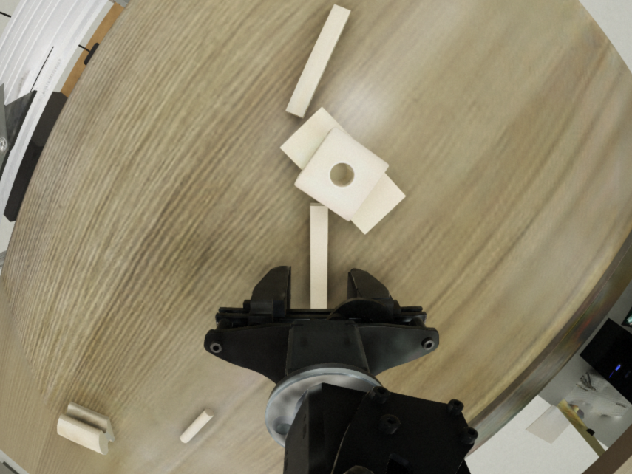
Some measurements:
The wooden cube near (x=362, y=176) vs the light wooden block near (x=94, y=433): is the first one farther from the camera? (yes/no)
No
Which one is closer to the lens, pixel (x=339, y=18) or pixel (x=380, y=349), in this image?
Pixel (x=380, y=349)
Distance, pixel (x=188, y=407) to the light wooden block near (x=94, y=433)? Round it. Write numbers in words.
Ten centimetres
